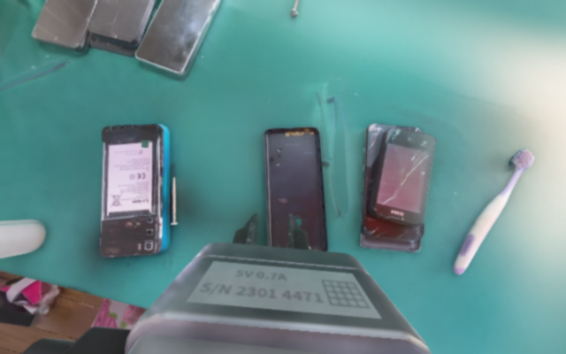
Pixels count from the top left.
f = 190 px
What 3D move, in the hand's own frame, puts the fingertips on the open black phone at (138, 177)? I need it in inches. Leave out the unit. Positive means right and up and forward. -> -6.8, +0.5, +2.5
Quick one: depth of the silver phone at (180, 38)? I need it in inches. Leave out the unit. -> 10.6
How much lateral travel brings the tool tip in line with the small black cracked phone at (401, 194)? I need it in inches. Leave out the unit. Count right as positive. -> +6.0
I want to touch the phone at (61, 26). How should I move, in my own frame? I need it in inches. Leave out the unit. Count right and up and forward as positive. -> -12.3, +7.9, +7.1
I want to know the distance between the gripper fingertips and the spot at (33, 225). I need it in inches. Leave out the unit. -> 12.5
In its own camera frame, must the tool tip rise or drop to point straight at the silver phone at (180, 38)? -> up
Operator question: is the spot at (374, 228) on the right of the gripper? Reply YES or NO. -> YES.
